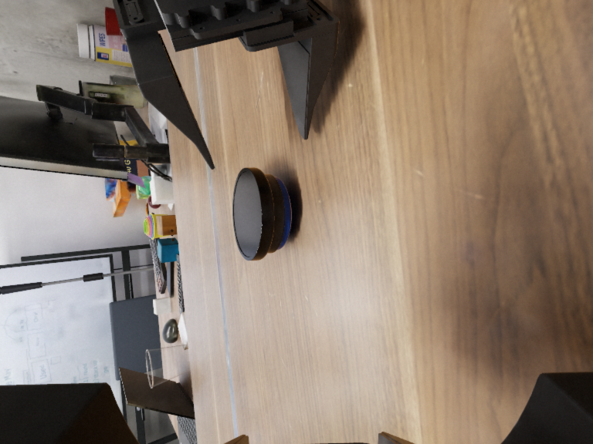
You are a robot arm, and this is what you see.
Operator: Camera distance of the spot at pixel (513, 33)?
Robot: 5.7 inches
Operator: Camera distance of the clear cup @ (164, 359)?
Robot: 30.8 inches
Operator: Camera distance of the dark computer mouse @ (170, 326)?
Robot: 41.5 inches
